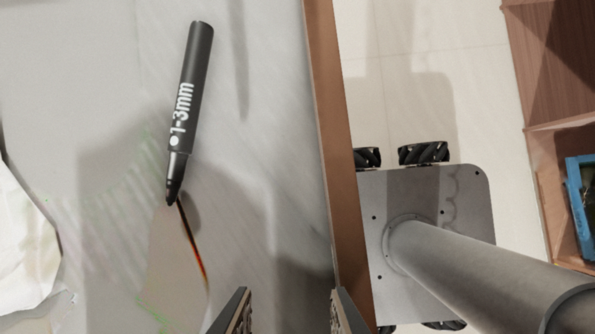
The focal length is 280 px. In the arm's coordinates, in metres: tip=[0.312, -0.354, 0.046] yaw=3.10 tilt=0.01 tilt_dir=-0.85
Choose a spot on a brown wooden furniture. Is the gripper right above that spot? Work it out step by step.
Brown wooden furniture: at (342, 244)
Where the gripper would land: (293, 277)
Error right in the picture: about 0.030 m
Error up in the picture: about 0.025 m
Picture right, in the arm's axes = (cos(yaw), sin(yaw)) = (cos(3.10), sin(3.10)) = (-0.999, 0.042)
Picture up, in the arm's axes = (-sin(yaw), cos(yaw)) = (-0.042, -0.999)
Move = error right * picture right + error up * picture up = 0.030 * (-0.999, 0.042) + 0.025 * (-0.042, -0.999) = (-0.031, -0.024) m
Target = tip + move = (0.312, -0.354) + (-0.031, -0.024) = (0.281, -0.378) m
Length of the move = sqrt((-0.031)^2 + (-0.024)^2) = 0.039 m
Lined up (within 0.02 m)? 0.039 >= 0.02, so no
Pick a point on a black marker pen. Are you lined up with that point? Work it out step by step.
Black marker pen: at (185, 125)
Where the gripper would land: (293, 277)
Error right in the picture: about -0.069 m
Error up in the picture: about 0.100 m
Picture right, in the arm's axes = (cos(yaw), sin(yaw)) = (cos(3.10), sin(3.10)) = (-0.999, 0.042)
Picture up, in the arm's axes = (-sin(yaw), cos(yaw)) = (-0.042, -0.999)
Move = error right * picture right + error up * picture up = -0.069 * (-0.999, 0.042) + 0.100 * (-0.042, -0.999) = (0.065, -0.103) m
Target = tip + move = (0.312, -0.354) + (0.065, -0.103) = (0.377, -0.457) m
Length of the move = sqrt(0.065^2 + (-0.103)^2) = 0.122 m
Lined up (within 0.02 m)? 0.122 >= 0.02, so no
